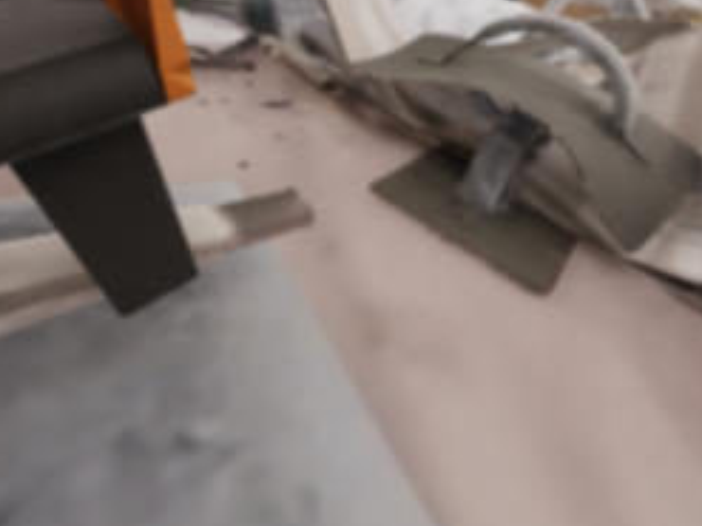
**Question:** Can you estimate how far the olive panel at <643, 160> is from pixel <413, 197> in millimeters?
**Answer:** 143

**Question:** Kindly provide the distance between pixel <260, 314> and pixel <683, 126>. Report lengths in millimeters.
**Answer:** 357

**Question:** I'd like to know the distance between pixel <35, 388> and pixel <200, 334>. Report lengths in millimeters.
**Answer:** 44

